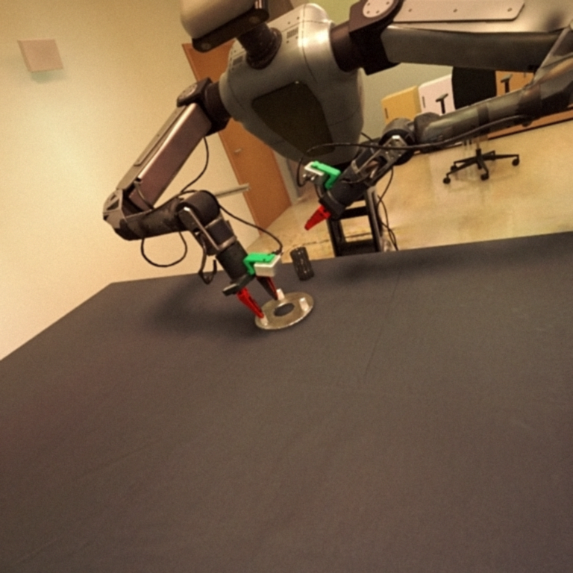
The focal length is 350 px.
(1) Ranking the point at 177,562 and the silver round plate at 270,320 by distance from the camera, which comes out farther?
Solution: The silver round plate at 270,320.
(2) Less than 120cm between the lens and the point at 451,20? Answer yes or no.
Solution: Yes.
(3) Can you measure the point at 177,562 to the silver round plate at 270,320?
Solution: Roughly 44.7cm.
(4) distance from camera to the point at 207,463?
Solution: Roughly 50.4cm.
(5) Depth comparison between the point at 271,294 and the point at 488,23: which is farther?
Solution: The point at 271,294.
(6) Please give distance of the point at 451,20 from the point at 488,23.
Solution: Roughly 6.0cm.
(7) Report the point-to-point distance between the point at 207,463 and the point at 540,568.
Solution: Roughly 38.7cm.
